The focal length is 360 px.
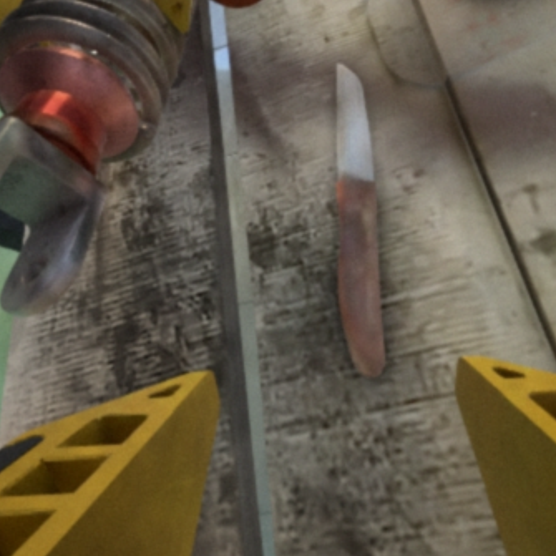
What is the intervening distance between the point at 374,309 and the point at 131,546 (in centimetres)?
12.2

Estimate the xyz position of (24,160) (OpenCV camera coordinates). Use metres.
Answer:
(-0.064, -0.034, 0.102)

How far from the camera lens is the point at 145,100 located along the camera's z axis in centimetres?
13.9

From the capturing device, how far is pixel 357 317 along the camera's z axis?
6.46 inches

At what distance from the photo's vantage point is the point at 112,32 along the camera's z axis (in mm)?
129

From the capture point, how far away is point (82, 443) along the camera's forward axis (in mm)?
77

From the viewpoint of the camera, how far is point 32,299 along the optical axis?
102 millimetres

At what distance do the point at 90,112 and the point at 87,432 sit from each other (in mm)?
100

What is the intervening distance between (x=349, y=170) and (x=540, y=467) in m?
0.158

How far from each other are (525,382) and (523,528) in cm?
2.5

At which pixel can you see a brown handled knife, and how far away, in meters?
(359,186), 0.177 meters

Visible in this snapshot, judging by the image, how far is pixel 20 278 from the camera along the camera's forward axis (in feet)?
0.363

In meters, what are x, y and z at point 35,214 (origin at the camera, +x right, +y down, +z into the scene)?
(-0.070, -0.023, 0.120)

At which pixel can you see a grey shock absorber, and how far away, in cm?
[55,110], 11.5 cm

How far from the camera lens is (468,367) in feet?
0.268

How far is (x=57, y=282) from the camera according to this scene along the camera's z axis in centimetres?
10.2
